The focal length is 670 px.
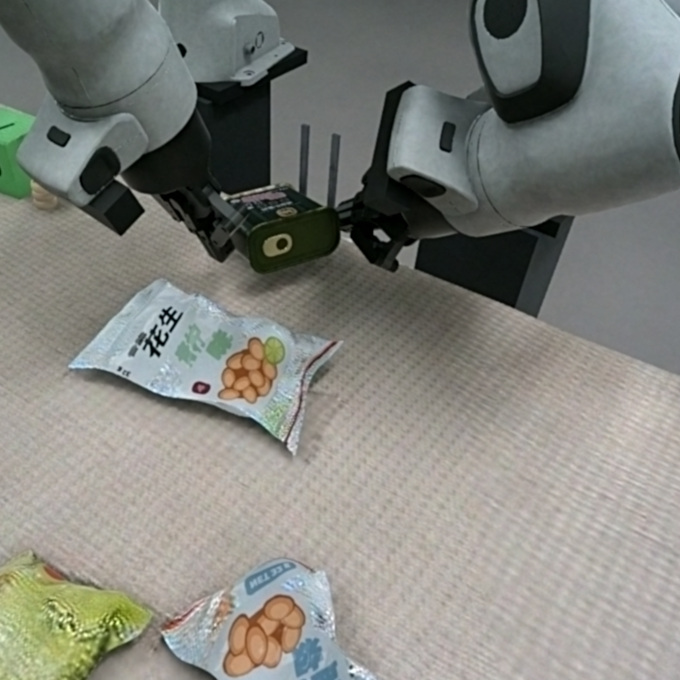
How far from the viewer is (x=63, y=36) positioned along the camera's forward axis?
368 mm

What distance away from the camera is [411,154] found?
46.1 centimetres

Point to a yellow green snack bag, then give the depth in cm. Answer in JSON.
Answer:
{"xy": [23, 626], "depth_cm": 37.4}

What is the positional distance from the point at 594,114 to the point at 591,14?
2.09 inches

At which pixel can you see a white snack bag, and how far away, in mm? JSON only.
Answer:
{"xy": [272, 372], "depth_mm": 537}

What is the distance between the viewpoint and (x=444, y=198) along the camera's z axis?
0.486m

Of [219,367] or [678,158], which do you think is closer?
[678,158]

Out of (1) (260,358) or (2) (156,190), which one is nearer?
(2) (156,190)

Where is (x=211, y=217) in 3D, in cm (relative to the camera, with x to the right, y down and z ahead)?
(-10.9, -10.3, 56.2)

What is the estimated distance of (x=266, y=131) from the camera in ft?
3.570

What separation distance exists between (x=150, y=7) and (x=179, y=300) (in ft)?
0.759

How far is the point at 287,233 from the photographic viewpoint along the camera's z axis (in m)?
0.616

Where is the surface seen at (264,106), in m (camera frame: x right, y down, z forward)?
(-0.119, -0.367, 1.056)

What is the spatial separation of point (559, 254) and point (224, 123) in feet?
1.682

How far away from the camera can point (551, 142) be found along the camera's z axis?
419 millimetres

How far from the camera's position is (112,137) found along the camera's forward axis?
0.423 metres

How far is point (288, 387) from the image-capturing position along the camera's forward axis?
0.529 meters

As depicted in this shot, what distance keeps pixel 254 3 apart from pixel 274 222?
0.527 m

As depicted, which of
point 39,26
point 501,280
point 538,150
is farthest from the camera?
point 501,280
